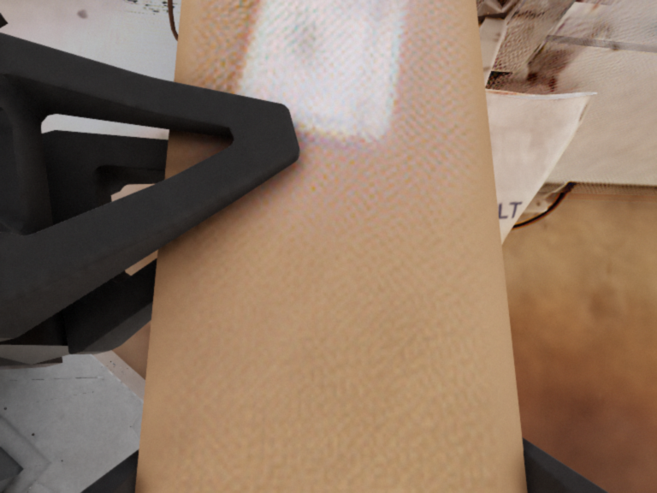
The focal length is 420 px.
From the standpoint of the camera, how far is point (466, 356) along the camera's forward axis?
0.309ft

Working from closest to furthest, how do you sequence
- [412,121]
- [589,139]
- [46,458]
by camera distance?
[412,121] → [46,458] → [589,139]

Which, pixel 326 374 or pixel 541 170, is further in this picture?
pixel 541 170

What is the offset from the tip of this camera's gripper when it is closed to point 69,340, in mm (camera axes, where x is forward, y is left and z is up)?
(11, 71, 26)

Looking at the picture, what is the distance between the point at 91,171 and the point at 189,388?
2.93 inches

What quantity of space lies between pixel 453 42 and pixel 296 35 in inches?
1.67

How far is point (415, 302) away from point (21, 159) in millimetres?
92

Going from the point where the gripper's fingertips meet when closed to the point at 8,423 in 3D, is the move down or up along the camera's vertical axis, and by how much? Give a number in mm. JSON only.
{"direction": "down", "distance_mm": 244}

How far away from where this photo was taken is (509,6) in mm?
534

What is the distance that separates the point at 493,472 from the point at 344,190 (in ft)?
0.229

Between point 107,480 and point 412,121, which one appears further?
point 412,121

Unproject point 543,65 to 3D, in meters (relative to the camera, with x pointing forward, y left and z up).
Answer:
(0.733, -0.373, 0.313)

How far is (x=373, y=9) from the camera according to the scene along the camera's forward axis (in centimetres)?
11.6

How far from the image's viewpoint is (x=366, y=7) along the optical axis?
116 millimetres

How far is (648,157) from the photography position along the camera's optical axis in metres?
1.062

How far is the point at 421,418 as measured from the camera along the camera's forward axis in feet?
0.298

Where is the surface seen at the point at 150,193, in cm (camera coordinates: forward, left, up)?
(9.1, 3.9, 1.2)

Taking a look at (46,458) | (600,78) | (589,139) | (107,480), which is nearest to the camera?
(107,480)

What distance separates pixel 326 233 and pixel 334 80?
42 millimetres

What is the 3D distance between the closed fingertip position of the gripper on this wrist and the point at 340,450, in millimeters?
17

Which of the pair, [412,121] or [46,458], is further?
[46,458]

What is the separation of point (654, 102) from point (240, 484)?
3.495ft

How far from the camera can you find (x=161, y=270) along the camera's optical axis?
98 millimetres

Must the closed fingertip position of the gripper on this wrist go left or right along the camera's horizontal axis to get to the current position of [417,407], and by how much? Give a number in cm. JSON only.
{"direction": "right", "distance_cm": 1.9}

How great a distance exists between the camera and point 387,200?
10.3cm

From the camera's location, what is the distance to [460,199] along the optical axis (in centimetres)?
10.3

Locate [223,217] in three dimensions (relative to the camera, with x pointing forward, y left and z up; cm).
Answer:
(10.1, 2.5, 0.7)
